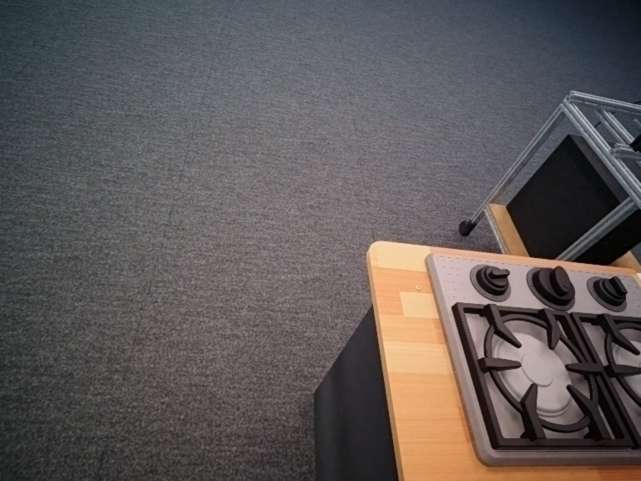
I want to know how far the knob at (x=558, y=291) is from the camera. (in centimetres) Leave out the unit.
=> 41.5
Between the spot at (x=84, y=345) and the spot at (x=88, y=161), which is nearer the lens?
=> spot at (x=84, y=345)
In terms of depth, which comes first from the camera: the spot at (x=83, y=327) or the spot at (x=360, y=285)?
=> spot at (x=83, y=327)
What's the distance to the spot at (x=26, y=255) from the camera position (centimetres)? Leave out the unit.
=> 88.9
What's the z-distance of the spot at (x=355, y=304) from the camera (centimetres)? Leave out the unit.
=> 100.6
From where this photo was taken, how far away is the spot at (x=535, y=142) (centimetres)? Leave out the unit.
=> 97.0
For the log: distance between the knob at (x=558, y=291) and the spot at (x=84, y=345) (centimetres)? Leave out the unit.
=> 86.2
